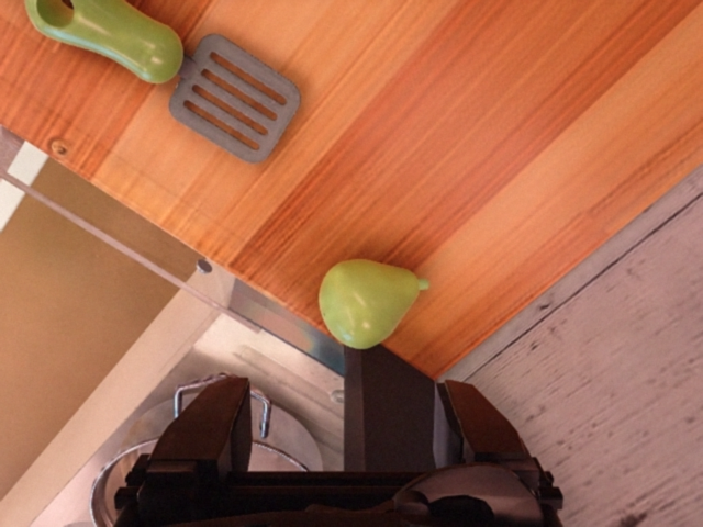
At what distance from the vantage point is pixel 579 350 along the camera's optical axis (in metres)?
0.221

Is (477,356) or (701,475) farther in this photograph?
(477,356)

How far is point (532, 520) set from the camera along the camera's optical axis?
0.128 meters

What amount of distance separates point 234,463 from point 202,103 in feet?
0.393

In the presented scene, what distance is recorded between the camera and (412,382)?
266 millimetres

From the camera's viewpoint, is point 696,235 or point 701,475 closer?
point 701,475

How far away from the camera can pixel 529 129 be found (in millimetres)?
219

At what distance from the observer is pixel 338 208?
0.770 feet

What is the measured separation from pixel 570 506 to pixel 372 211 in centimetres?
12.0

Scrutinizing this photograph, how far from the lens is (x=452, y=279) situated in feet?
0.829

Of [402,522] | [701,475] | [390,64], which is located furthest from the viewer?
[390,64]

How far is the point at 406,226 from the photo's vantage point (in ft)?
0.785

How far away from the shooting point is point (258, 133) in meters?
0.213

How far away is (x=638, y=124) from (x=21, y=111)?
0.707 ft

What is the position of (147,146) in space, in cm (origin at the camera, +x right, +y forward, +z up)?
(-7.3, 22.1, 4.2)

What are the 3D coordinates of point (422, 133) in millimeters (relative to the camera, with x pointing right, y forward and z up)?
(25, 219, 46)

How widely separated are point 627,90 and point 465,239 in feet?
0.253
